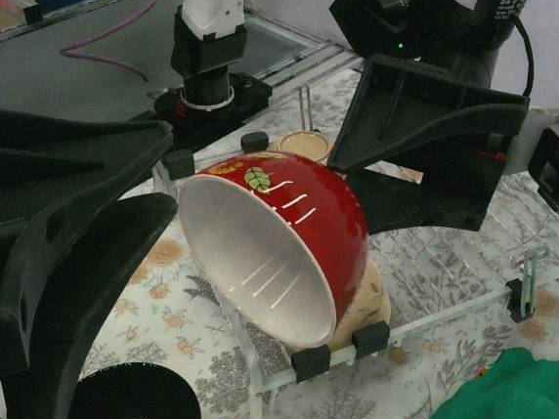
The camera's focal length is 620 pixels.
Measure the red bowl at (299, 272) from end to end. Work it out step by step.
Physical span ≈ 10.1 cm
Endpoints: (211, 166), (351, 306)
Span in pixels = √((351 − 211)² + (306 − 166)²) = 198 px
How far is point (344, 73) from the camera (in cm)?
100.4
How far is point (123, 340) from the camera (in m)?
0.60
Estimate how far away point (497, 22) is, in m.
0.43
